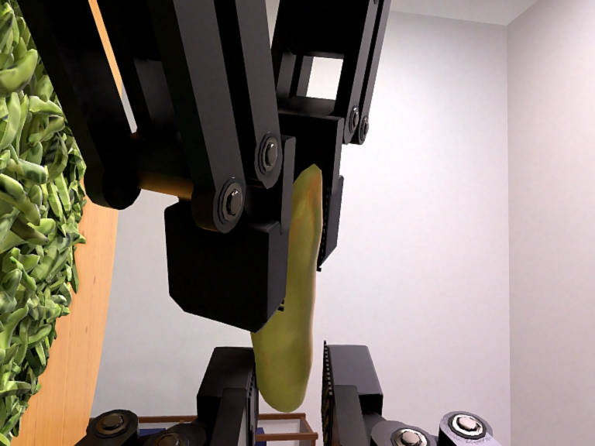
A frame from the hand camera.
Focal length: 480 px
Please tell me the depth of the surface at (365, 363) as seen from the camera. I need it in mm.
Around 87 millimetres.
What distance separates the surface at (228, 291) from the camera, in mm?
It's 73 millimetres away.
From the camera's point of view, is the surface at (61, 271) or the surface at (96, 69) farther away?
It's the surface at (61, 271).
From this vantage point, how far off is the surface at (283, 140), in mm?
Looks like 67 millimetres.
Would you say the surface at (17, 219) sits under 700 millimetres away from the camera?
yes
